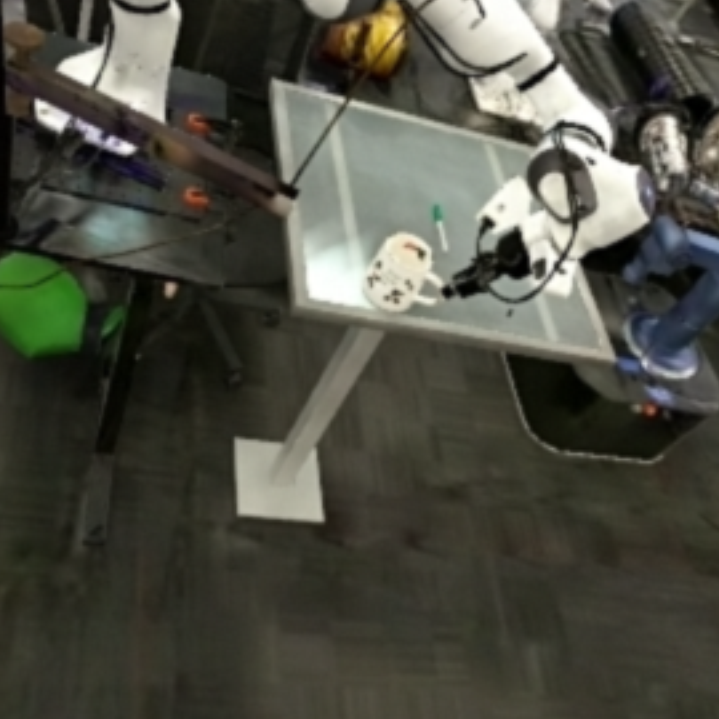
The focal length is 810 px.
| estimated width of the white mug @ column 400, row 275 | 0.12 m |
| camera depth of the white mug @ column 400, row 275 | 1.36 m |
